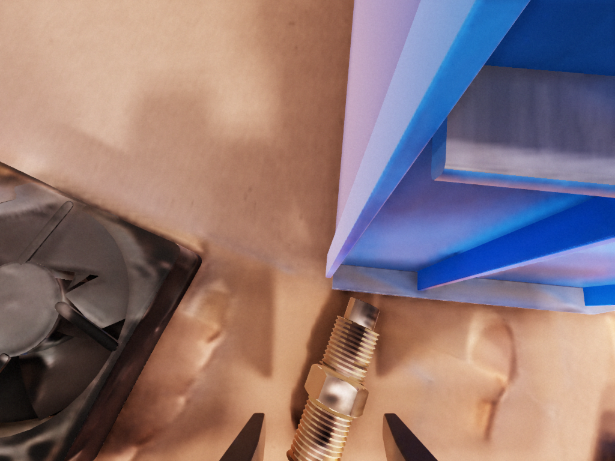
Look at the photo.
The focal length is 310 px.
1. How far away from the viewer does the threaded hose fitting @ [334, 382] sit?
About 11.3 centimeters
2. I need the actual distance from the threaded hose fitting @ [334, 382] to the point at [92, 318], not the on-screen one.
About 9.3 centimeters
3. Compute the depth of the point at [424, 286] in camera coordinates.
About 12.3 centimeters
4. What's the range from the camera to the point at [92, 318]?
About 11.6 centimeters
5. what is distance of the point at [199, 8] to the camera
About 18.3 centimeters
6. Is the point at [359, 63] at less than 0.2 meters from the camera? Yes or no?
Yes
